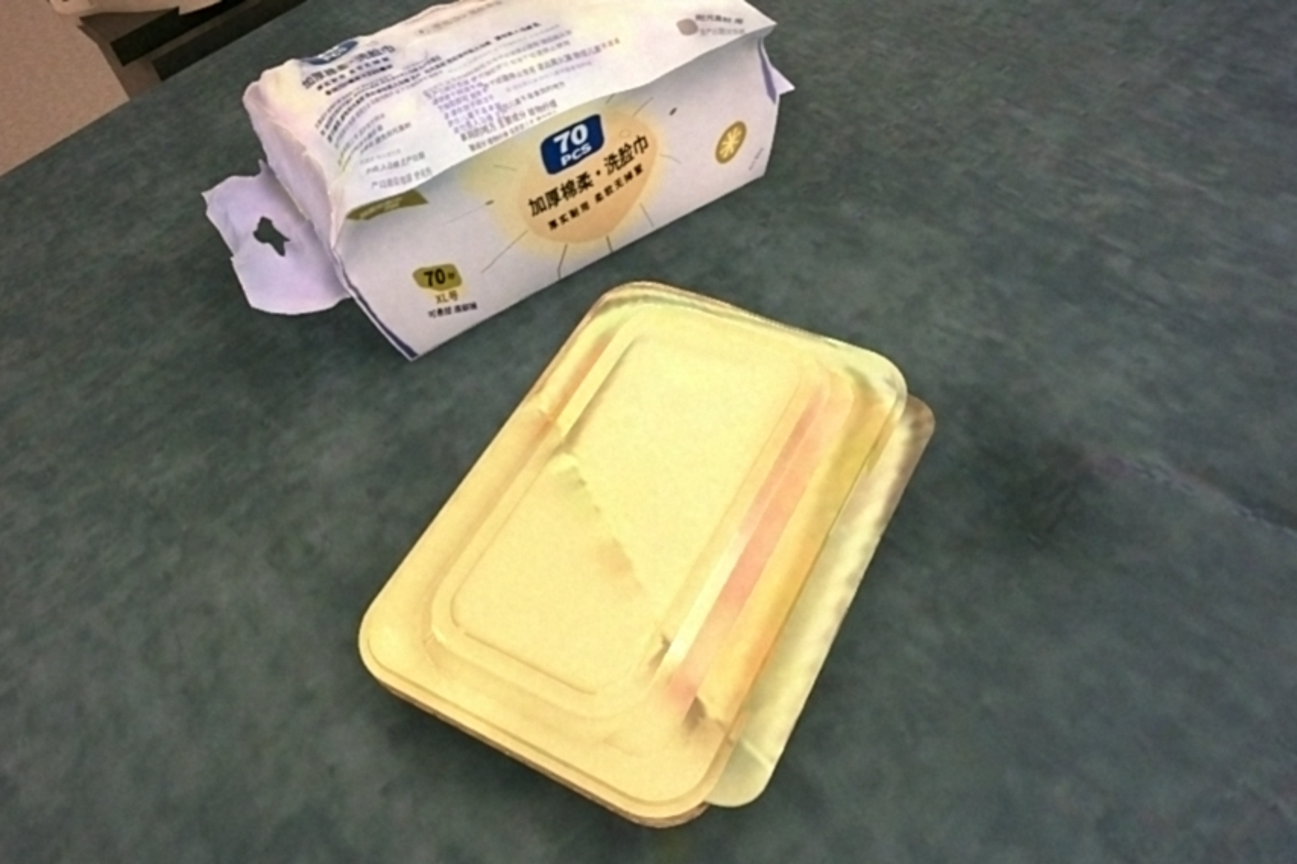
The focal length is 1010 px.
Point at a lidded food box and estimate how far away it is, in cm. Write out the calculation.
Location: (561, 567)
Edges: (489, 445), (836, 631)
Apparent span = √((836 − 489)² + (631 − 445)²) = 394 px
Actual span ≈ 14.2 cm
Depth = focal length × actual span / apparent span = 1010 × 14.2 / 394 = 36.4 cm
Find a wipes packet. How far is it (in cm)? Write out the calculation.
Location: (459, 125)
Edges: (234, 266), (760, 12)
Apparent span = √((760 − 234)² + (266 − 12)²) = 584 px
Actual span ≈ 25.4 cm
Depth = focal length × actual span / apparent span = 1010 × 25.4 / 584 = 43.9 cm
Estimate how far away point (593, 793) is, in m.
0.306
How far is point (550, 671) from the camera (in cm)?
31.2
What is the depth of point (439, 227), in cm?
43.6
